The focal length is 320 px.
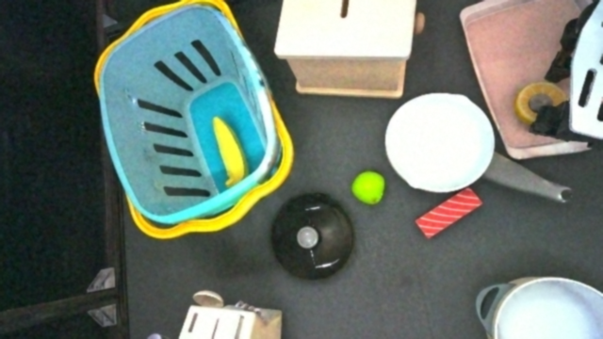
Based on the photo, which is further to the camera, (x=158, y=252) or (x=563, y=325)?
(x=158, y=252)

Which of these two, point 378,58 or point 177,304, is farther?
point 177,304

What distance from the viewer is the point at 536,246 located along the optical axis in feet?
1.194

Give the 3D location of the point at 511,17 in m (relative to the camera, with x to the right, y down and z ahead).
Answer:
(0.275, -0.199, 0.419)

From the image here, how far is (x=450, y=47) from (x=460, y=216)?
22.6 cm

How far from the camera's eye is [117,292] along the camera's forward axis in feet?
1.469

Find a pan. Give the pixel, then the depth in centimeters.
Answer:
(430, 162), 40.5 centimeters

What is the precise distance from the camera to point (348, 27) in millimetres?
349

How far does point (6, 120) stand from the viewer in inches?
14.99

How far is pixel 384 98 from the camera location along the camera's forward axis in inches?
17.24

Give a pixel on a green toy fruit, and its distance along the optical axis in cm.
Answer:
[368, 187], 37.9 cm

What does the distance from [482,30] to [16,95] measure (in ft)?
1.980

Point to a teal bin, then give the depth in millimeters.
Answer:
(156, 30), 393 millimeters

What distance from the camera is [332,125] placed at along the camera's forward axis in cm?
44.7

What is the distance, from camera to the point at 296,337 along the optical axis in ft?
1.318

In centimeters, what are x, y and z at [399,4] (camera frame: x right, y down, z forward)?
(10.4, -17.6, 34.1)

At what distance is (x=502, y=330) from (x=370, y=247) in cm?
16.4

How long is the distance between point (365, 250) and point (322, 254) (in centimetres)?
5.4

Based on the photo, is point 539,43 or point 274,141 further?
point 539,43

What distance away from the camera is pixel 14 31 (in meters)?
0.417
